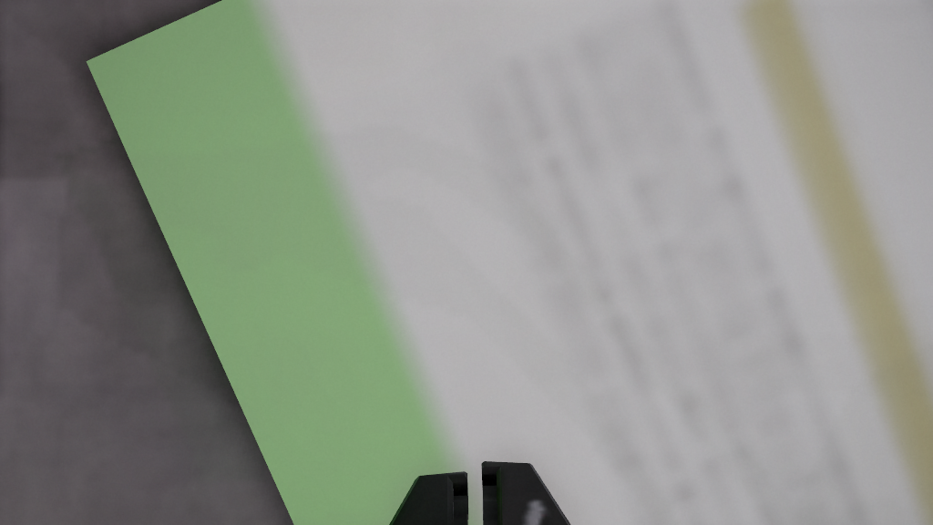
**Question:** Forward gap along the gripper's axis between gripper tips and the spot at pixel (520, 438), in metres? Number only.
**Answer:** 0.019

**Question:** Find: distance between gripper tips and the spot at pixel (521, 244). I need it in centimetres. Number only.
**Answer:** 3.1

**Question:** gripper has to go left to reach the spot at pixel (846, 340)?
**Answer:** no

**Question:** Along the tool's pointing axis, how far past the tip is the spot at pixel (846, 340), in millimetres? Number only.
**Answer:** 24

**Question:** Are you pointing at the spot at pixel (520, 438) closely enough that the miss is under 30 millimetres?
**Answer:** yes

